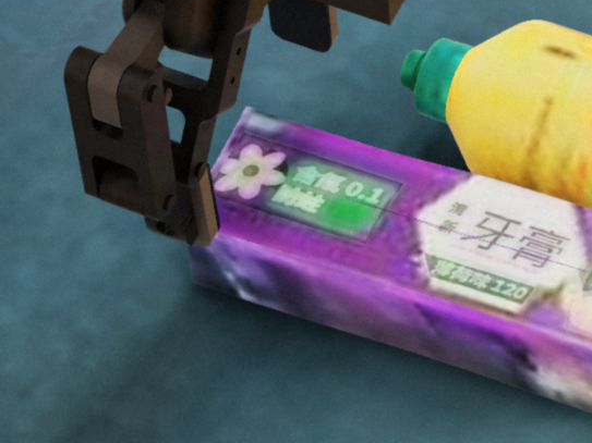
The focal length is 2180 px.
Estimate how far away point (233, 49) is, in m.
0.629
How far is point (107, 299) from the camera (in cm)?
75.3
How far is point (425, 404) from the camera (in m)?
0.725
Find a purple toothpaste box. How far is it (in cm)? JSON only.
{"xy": [363, 240], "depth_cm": 71.6}
